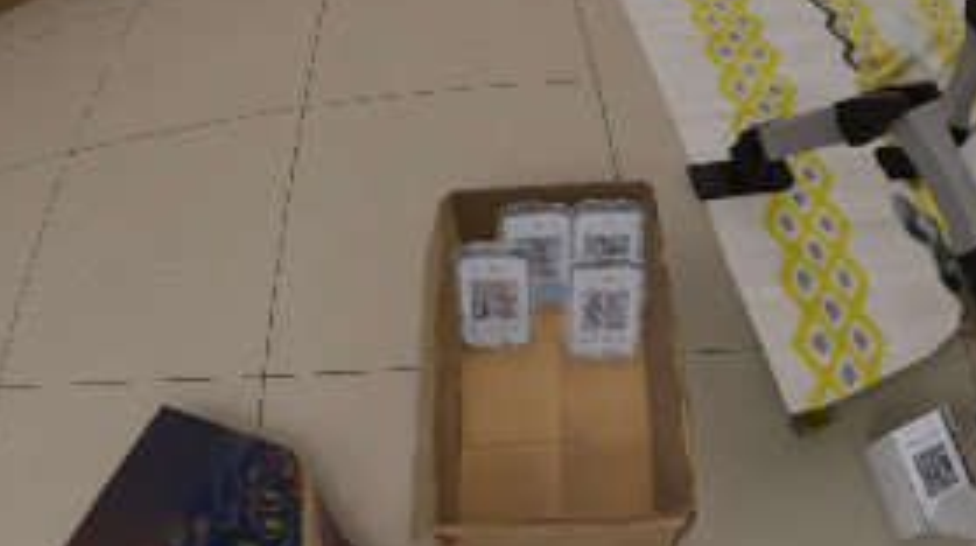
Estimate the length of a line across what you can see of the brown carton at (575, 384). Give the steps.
True size ≈ 33.8 cm
Endpoints: (416, 390), (685, 380)
Size in the image = √((685 - 416)² + (390 - 380)²) = 269 px
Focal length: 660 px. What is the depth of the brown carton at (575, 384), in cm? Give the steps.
Distance from the camera = focal length · true size / size in the image = 660 · 33.8 / 269 = 82.9 cm
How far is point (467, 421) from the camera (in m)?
0.931
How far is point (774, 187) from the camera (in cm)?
103.0
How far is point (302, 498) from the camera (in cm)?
87.4
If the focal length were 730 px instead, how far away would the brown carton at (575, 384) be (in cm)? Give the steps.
Distance from the camera = focal length · true size / size in the image = 730 · 33.8 / 269 = 91.7 cm
